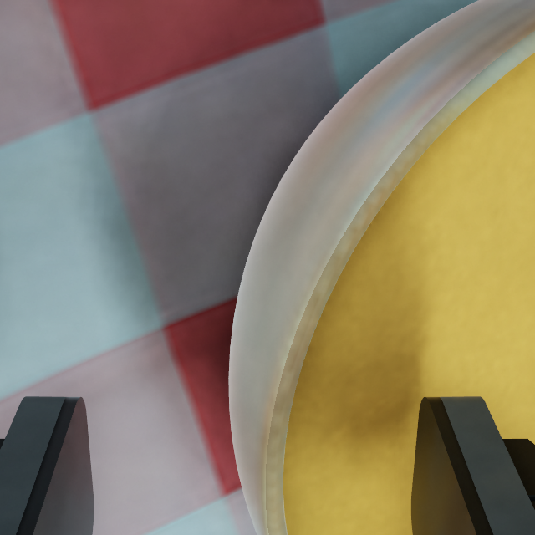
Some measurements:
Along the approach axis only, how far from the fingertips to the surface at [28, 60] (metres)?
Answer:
0.040
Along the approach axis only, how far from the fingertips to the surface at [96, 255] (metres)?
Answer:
0.045
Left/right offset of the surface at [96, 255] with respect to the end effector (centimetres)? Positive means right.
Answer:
-2.5
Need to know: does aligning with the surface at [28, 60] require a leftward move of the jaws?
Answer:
Yes.
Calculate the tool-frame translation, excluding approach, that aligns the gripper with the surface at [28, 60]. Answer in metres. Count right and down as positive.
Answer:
-0.032, -0.043
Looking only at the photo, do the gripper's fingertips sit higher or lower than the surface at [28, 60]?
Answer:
Lower.
